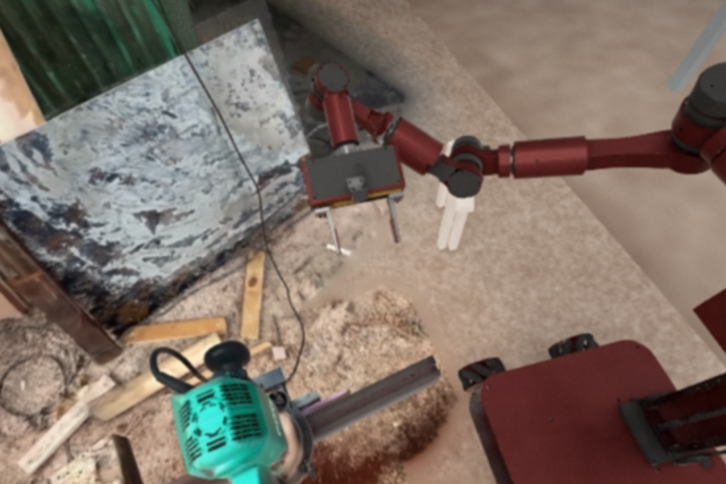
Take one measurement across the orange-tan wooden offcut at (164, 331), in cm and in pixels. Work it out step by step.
Real span ≈ 44.1 cm
Edges: (124, 338), (225, 322)
Span in pixels = √((225 - 124)² + (338 - 322)²) = 102 px
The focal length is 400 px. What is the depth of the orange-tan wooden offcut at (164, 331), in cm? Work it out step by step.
Distance = focal length × real span / span in pixels = 400 × 44.1 / 102 = 172.9 cm
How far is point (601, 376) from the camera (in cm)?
129.4
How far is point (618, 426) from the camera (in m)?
1.214
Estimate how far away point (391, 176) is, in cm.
65.8
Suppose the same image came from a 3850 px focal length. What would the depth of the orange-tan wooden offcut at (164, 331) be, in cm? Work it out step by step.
Distance = focal length × real span / span in pixels = 3850 × 44.1 / 102 = 1664.6 cm
